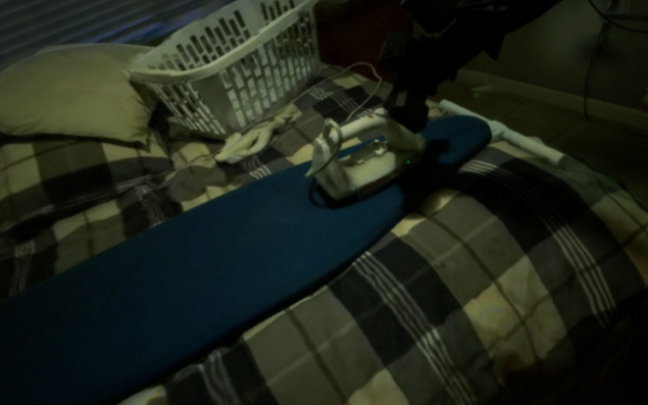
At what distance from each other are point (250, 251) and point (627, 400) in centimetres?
105.2

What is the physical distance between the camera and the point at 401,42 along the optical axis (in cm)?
58.8

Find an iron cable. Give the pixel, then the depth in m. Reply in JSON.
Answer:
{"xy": [329, 121], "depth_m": 0.659}

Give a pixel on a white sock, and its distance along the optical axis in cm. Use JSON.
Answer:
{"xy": [267, 134], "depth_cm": 102.8}

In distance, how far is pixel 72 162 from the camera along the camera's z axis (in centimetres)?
97.6

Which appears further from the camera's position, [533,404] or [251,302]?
[533,404]

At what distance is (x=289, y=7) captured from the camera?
1.34m

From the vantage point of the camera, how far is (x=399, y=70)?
1.901 feet

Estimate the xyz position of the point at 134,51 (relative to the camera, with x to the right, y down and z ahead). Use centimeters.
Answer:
(-62.1, -49.5, 127.8)

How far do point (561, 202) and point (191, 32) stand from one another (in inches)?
47.52

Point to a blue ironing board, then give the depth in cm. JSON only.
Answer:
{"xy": [245, 260], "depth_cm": 68.5}

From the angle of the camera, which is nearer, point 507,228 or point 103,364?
point 103,364

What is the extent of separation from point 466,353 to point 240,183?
60.0cm

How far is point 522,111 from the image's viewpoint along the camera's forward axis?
6.678 ft

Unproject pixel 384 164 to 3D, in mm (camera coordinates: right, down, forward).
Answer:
(114, -71, 737)

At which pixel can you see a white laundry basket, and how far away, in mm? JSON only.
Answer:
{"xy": [261, 83], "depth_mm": 1434}

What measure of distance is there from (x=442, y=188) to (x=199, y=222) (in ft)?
1.60

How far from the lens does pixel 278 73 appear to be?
1.46m

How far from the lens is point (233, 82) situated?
104.2cm

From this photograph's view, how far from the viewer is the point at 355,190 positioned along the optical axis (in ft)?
2.36

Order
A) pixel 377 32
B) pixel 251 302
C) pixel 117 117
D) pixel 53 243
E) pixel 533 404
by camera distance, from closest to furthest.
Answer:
pixel 251 302
pixel 533 404
pixel 53 243
pixel 117 117
pixel 377 32
